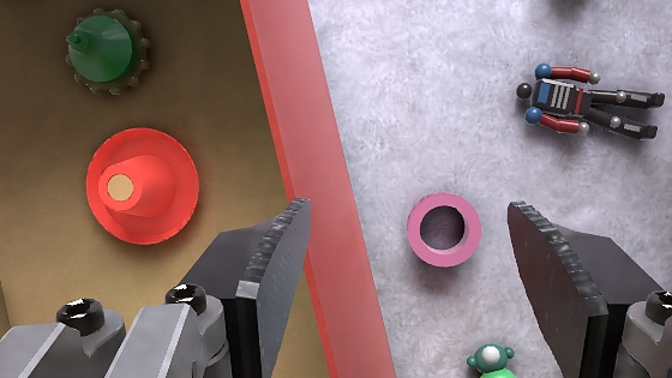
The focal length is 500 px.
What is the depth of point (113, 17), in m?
0.283
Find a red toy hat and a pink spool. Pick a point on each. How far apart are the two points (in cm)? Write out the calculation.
Red toy hat: pixel (141, 190), depth ≈ 26.2 cm
Pink spool: pixel (418, 209), depth ≈ 28.3 cm
Gap across the image ≈ 14.8 cm
Depth gap = 28.3 − 26.2 = 2.1 cm
Distance = √(gap across the image² + depth gap²) = √(14.8² + 2.1²) = 14.9 cm
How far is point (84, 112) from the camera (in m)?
0.295
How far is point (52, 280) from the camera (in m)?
0.301
